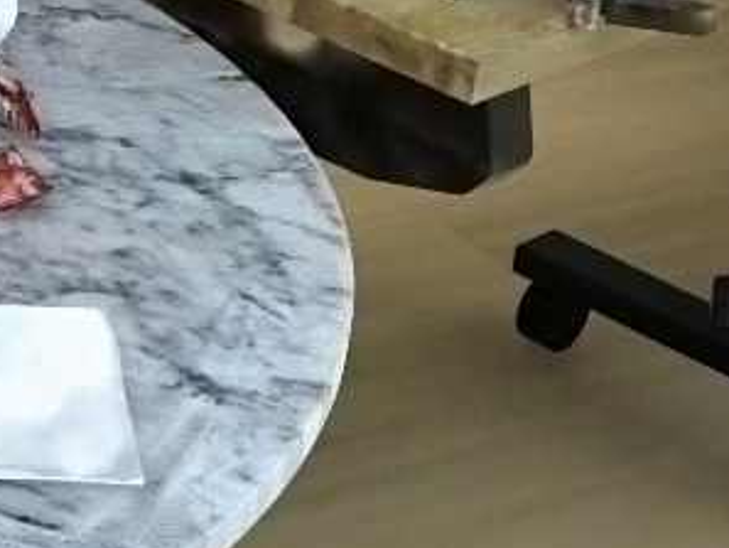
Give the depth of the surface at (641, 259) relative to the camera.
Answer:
Around 10.7 feet
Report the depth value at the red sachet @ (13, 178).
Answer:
Around 4.8 feet
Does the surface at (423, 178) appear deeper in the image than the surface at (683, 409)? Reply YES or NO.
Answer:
NO
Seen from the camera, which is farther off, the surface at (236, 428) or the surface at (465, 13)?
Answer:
The surface at (465, 13)
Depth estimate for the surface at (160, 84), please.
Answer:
Around 5.3 feet
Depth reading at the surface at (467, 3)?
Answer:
Around 5.5 feet
